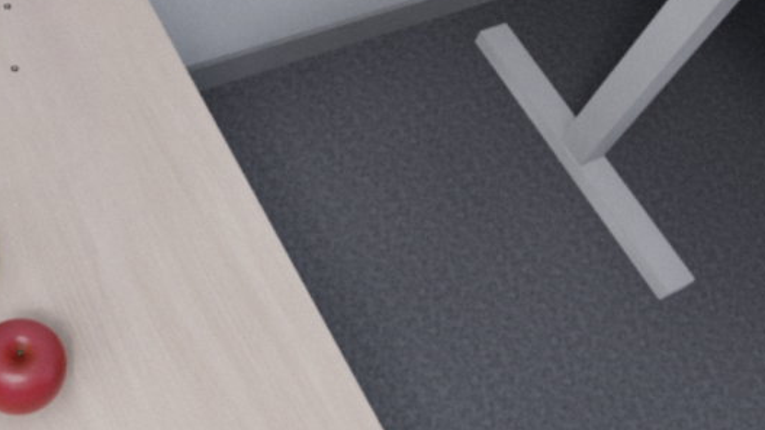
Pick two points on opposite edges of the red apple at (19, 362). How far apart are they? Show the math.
Actual span ≈ 7.5 cm
Opposite edges: (19, 318), (19, 415)
Apparent span = 415 - 318 = 97 px
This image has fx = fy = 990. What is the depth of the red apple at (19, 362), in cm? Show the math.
Depth = focal length × actual span / apparent span = 990 × 7.5 / 97 = 76.5 cm
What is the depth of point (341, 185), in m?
1.88
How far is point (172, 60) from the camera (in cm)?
103.7
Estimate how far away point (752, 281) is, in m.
1.92
